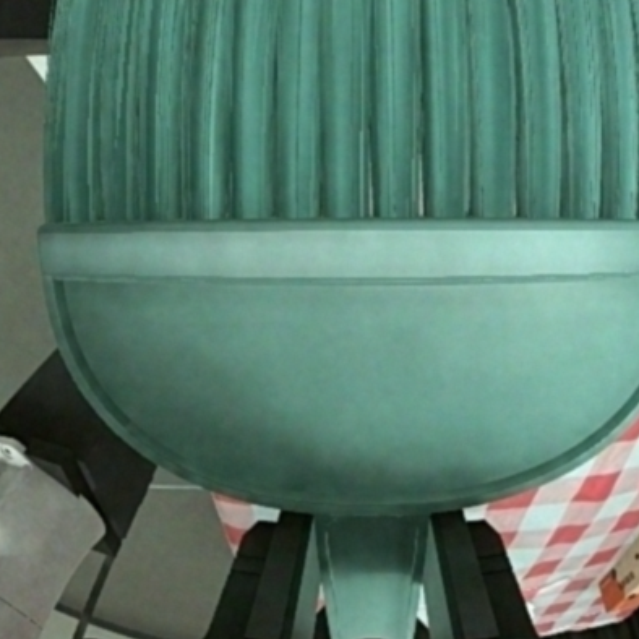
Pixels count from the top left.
Please estimate how far the green brush at pixel (547, 47) lies from the spot at (219, 360). I need it in cm. No need to be exact. 7
Report the depth value at the green brush at pixel (547, 47). I need it in cm. No need to be exact. 5
Depth estimate for the spot at (294, 274), please. I need it in cm. No need to be exact. 6
Tell me: the spot at (458, 148) or the spot at (197, 480), which is nearer the camera? spot at (458, 148)
